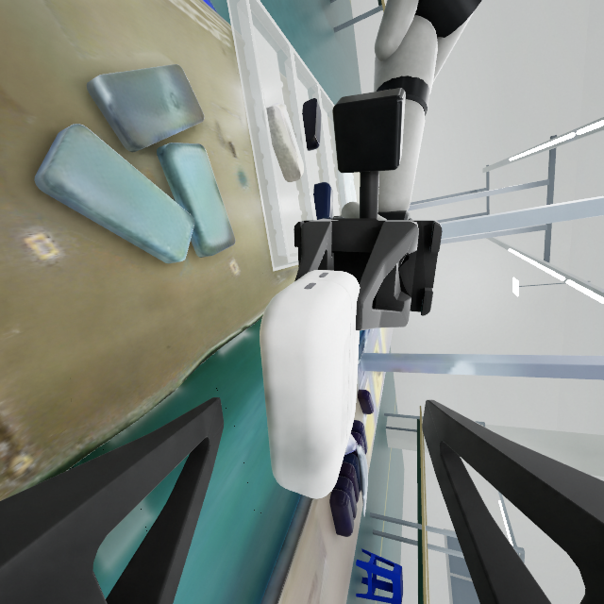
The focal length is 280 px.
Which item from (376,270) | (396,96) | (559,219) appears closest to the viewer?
(376,270)

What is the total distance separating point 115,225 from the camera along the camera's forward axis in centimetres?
16.2

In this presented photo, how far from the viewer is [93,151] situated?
0.149 metres

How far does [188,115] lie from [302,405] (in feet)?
0.775

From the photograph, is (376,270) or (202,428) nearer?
(202,428)

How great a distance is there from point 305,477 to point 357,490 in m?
0.532

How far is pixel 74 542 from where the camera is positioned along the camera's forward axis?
0.151 feet

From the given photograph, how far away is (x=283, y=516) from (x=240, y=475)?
0.136 meters

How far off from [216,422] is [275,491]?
322 millimetres

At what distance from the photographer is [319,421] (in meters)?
0.095

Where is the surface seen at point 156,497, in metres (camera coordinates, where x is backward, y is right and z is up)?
(-0.205, -0.107, -0.144)

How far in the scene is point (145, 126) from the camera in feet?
0.596

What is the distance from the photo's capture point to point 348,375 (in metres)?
0.119

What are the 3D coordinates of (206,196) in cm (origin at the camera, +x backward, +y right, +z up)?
(-22.7, -7.8, 8.6)

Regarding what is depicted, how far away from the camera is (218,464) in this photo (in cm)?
26.7

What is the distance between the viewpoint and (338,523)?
487mm

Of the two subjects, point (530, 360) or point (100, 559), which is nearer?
point (100, 559)
